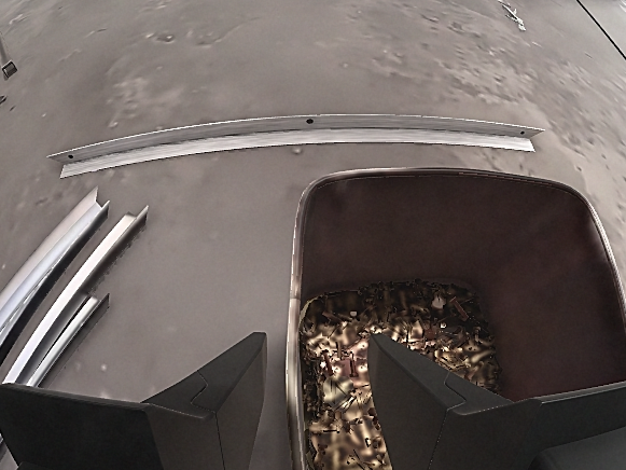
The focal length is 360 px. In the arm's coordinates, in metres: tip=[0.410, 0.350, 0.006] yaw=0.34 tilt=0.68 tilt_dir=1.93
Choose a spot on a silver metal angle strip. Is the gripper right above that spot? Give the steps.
Silver metal angle strip: pixel (291, 134)
Spot straight below the gripper: (309, 376)
Error right in the image: about -0.016 m
Error up in the image: about 0.206 m
Image right, in the arm's axes = (cos(yaw), sin(yaw)) = (cos(0.34), sin(0.34)) = (0.943, 0.333)
Image up, in the arm's axes = (-sin(yaw), cos(yaw)) = (-0.333, 0.943)
Move = error right * image right + error up * image up = -0.016 * (0.943, 0.333) + 0.206 * (-0.333, 0.943) = (-0.084, 0.189) m
New position = tip + move = (0.410, 0.350) + (-0.084, 0.189) = (0.326, 0.539) m
Distance to move = sqrt((-0.084)^2 + 0.189^2) = 0.207 m
Lined up (within 0.02 m)? 0.207 >= 0.02, so no
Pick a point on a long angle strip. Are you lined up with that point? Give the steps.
Long angle strip: pixel (69, 307)
Spot straight below the gripper: (309, 376)
Error right in the image: about -0.181 m
Error up in the image: about 0.042 m
Image right, in the arm's axes = (cos(yaw), sin(yaw)) = (cos(0.34), sin(0.34)) = (0.943, 0.333)
Image up, in the arm's axes = (-sin(yaw), cos(yaw)) = (-0.333, 0.943)
Move = error right * image right + error up * image up = -0.181 * (0.943, 0.333) + 0.042 * (-0.333, 0.943) = (-0.185, -0.021) m
New position = tip + move = (0.410, 0.350) + (-0.185, -0.021) = (0.225, 0.329) m
Distance to move = sqrt((-0.185)^2 + (-0.021)^2) = 0.186 m
Lined up (within 0.02 m)? 0.186 >= 0.02, so no
